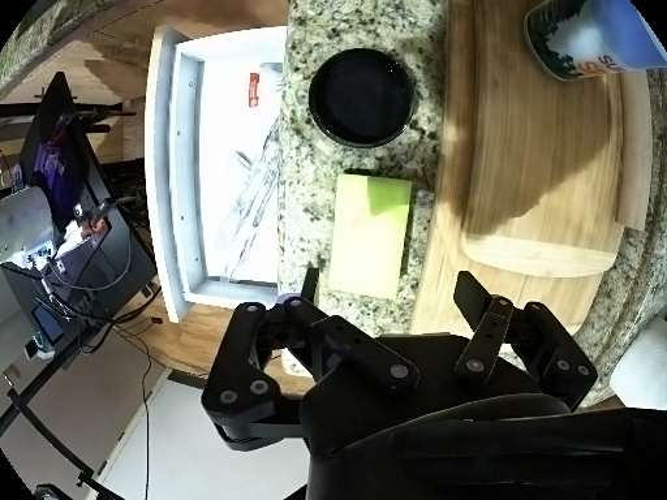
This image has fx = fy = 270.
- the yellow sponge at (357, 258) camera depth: 10 in
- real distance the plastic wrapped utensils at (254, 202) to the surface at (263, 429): 14 in
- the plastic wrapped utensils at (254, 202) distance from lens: 15 in
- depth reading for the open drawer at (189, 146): 14 in
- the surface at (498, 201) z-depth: 9 in
